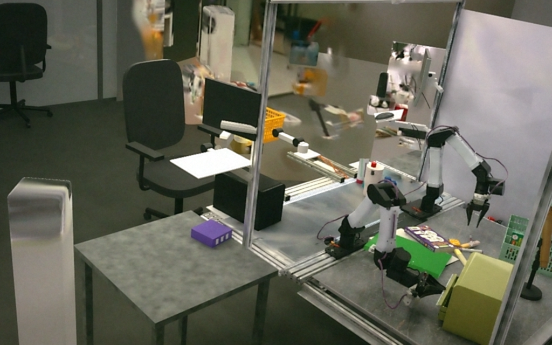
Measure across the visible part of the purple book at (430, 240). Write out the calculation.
True size ≈ 20.1 cm
Edge pixels: (412, 226), (447, 252)
Size in the image = √((447 - 412)² + (252 - 226)²) = 44 px
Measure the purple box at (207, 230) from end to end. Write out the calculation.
True size ≈ 13.7 cm
Edge pixels: (196, 225), (226, 240)
Size in the image = √((226 - 196)² + (240 - 225)²) = 34 px
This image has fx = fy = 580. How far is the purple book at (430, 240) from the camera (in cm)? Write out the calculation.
Depth = focal length × true size / size in the image = 580 × 20.1 / 44 = 265.0 cm
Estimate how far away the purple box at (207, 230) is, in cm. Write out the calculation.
Depth = focal length × true size / size in the image = 580 × 13.7 / 34 = 233.7 cm
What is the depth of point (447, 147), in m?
3.007
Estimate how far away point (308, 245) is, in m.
2.394
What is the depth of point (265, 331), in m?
3.036
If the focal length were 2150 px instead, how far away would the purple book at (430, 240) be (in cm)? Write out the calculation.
Depth = focal length × true size / size in the image = 2150 × 20.1 / 44 = 982.2 cm
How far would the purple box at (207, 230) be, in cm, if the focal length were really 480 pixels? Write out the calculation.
Depth = focal length × true size / size in the image = 480 × 13.7 / 34 = 193.4 cm
